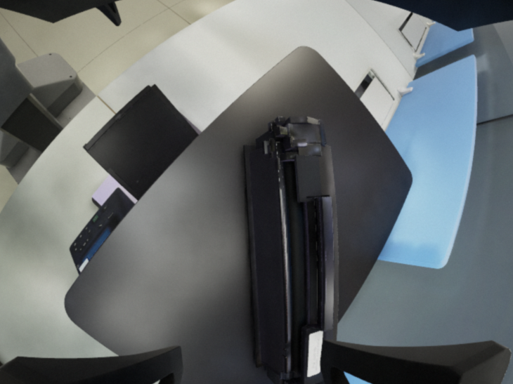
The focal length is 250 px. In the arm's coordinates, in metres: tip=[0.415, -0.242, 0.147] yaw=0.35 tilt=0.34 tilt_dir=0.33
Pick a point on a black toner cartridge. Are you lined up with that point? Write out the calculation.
Black toner cartridge: pixel (285, 318)
Going straight down, the gripper lands at: (201, 283)
Gap right in the image ≈ 0.062 m
Gap up in the image ≈ -0.024 m
Image right, in the arm's axes = (cos(yaw), sin(yaw)) = (cos(0.35), sin(0.35)) = (0.939, 0.343)
Image up, in the arm's axes = (-sin(yaw), cos(yaw)) = (-0.343, 0.939)
Move = gap right × image right + gap up × image up = 0.062 × (0.939, 0.343) + (-0.024) × (-0.343, 0.939) = (0.066, -0.001) m
New position = tip + move = (0.415, -0.242) + (0.066, -0.001) = (0.481, -0.243) m
Distance to move = √(0.066² + (-0.001)²) = 0.066 m
Lined up (within 0.02 m)? 0.066 ≥ 0.02, so no
